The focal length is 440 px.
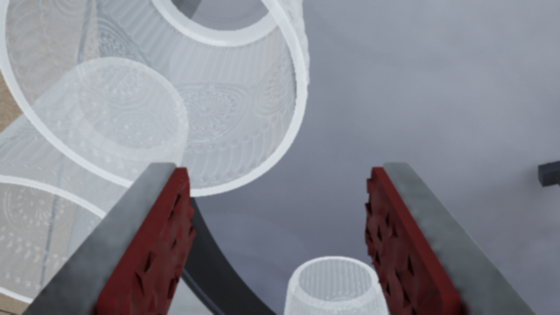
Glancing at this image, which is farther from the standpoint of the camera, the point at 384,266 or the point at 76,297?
the point at 384,266

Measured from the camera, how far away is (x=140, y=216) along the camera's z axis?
6.4 cm

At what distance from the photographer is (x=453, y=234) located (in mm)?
59

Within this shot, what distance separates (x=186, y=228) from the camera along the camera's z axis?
0.083 meters

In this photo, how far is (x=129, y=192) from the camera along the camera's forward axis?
0.071 meters

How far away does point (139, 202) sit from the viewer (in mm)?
68

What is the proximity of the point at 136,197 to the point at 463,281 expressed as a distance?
4.9 cm

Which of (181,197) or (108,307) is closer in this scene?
(108,307)

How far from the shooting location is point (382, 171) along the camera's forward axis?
0.081 metres

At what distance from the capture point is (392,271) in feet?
0.220

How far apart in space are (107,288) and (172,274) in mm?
24

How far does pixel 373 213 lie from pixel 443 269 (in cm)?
2.9

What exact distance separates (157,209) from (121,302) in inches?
0.79

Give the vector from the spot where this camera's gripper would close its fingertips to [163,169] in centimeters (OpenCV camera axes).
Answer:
(-2.2, -0.7, -0.6)

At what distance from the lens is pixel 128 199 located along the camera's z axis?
0.069 m

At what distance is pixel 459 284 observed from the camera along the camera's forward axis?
0.049 m

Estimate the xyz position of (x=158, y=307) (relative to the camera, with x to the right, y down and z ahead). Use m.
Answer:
(-0.018, 0.022, 0.064)

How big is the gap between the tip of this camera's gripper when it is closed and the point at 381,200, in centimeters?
2.1

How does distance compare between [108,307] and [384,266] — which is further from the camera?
[384,266]

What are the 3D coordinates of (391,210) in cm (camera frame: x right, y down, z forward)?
(1.8, 0.8, 6.8)

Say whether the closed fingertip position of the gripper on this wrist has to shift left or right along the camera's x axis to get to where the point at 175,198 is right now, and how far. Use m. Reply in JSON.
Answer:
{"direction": "left", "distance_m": 0.017}

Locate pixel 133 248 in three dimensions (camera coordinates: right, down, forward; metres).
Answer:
(-0.019, 0.012, 0.057)
